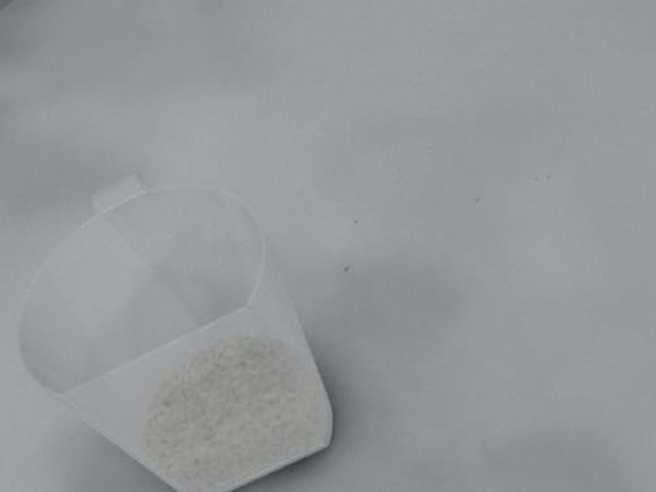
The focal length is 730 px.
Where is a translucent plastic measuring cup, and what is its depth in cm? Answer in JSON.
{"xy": [233, 381], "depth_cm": 18.7}
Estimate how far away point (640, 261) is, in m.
0.232
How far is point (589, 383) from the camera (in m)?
0.214
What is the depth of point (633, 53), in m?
0.288
